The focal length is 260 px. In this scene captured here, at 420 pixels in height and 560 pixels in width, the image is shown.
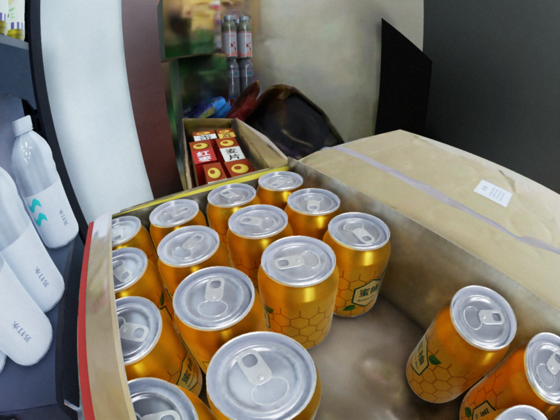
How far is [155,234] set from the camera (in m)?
0.242

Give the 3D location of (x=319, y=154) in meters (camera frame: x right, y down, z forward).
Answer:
(0.056, -0.079, 0.356)

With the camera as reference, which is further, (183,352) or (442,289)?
(442,289)

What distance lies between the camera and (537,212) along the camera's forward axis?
0.609 ft

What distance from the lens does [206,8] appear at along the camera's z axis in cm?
60.8

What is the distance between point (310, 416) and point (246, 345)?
54 mm

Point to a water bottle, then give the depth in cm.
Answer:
(52, 218), 25.0 cm

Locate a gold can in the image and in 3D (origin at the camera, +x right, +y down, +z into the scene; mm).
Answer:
[457, 355], at (112, 92, 115)

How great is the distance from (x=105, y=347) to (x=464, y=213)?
305mm

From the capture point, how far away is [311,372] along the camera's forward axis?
0.376ft

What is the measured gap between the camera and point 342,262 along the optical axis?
0.206 m

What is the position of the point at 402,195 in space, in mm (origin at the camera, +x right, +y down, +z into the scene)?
(126, -15, 243)

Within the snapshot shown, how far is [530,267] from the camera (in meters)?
0.133

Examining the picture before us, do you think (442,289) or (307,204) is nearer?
(442,289)

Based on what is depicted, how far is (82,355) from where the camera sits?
0.335ft

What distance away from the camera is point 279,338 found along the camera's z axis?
0.437 ft

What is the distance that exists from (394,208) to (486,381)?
0.176 metres

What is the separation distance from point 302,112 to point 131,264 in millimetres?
817

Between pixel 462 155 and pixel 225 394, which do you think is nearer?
pixel 225 394
